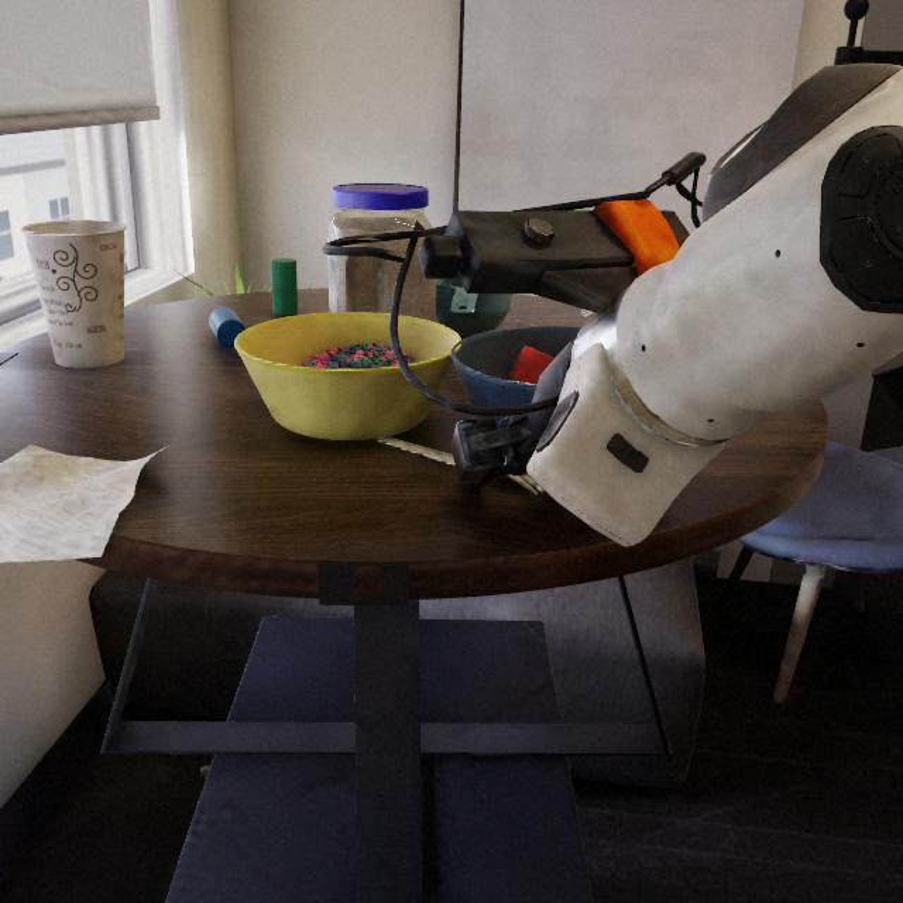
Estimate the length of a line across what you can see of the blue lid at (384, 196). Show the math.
Real span: about 9.2 cm
Endpoints: (331, 196), (428, 196)
Apparent span = 428 - 331 = 97 px
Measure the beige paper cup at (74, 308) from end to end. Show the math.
Real span: about 14.4 cm
Endpoints: (74, 220), (74, 368)
Apparent span = 368 - 220 = 148 px
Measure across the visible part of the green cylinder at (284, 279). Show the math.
Real span: about 6.3 cm
Endpoints: (284, 258), (284, 314)
Apparent span = 314 - 258 = 56 px
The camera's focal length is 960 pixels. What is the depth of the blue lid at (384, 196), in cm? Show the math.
Distance = focal length * real span / apparent span = 960 * 9.2 / 97 = 91.1 cm
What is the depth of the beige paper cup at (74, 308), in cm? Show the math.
Distance = focal length * real span / apparent span = 960 * 14.4 / 148 = 93.4 cm
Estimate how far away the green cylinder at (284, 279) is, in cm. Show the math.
Distance = focal length * real span / apparent span = 960 * 6.3 / 56 = 108.0 cm
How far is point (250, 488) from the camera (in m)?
0.628
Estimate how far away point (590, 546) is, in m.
0.561
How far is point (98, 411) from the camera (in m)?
0.767
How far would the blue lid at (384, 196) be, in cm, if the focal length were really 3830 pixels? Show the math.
Distance = focal length * real span / apparent span = 3830 * 9.2 / 97 = 363.3 cm
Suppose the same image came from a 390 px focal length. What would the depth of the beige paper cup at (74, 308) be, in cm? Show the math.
Distance = focal length * real span / apparent span = 390 * 14.4 / 148 = 37.9 cm
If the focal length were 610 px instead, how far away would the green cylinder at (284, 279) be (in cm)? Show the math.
Distance = focal length * real span / apparent span = 610 * 6.3 / 56 = 68.6 cm
